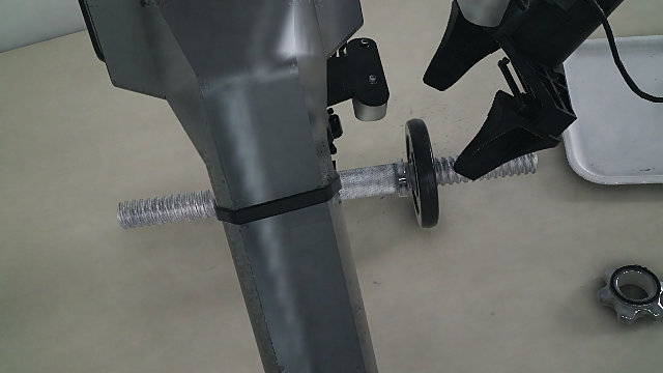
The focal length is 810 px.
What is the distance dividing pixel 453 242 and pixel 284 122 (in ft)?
1.512

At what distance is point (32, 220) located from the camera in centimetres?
76.3

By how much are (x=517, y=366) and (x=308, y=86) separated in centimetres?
41.7

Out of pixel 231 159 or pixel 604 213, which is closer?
pixel 231 159

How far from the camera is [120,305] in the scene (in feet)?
2.250

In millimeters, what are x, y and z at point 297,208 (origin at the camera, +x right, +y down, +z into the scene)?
(-11, 7, 261)

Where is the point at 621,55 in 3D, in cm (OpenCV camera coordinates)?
(29.2, -13.2, 82.1)

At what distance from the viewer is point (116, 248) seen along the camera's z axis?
0.728m

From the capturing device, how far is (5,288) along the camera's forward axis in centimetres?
71.1

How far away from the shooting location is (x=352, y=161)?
2.522 ft

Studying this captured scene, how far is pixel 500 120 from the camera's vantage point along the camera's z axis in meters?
0.539

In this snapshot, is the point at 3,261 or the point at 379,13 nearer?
the point at 3,261

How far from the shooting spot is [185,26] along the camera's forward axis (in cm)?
24.6

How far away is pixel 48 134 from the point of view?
84.2 cm

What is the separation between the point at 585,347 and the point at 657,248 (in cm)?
11.6

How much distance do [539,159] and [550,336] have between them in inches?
7.38

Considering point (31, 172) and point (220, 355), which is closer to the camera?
point (220, 355)
